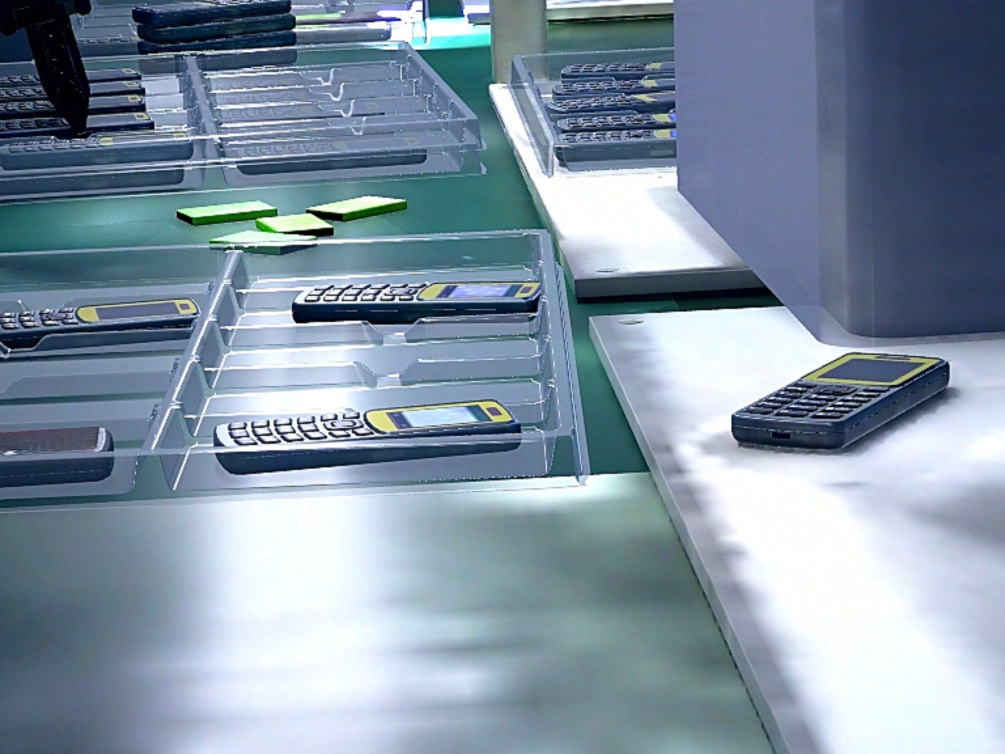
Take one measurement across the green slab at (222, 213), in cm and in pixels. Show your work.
True span ≈ 5.9 cm
Edges: (178, 218), (275, 208)
Apparent span = sqrt((275 - 178)^2 + (218 - 208)^2) = 98 px
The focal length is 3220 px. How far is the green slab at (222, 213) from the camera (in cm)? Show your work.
Distance = focal length * true span / apparent span = 3220 * 5.9 / 98 = 193.9 cm
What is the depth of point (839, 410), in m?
1.246
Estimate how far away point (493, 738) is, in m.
0.960
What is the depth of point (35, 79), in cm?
241.1
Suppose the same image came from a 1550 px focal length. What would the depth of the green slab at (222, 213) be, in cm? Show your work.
Distance = focal length * true span / apparent span = 1550 * 5.9 / 98 = 93.3 cm
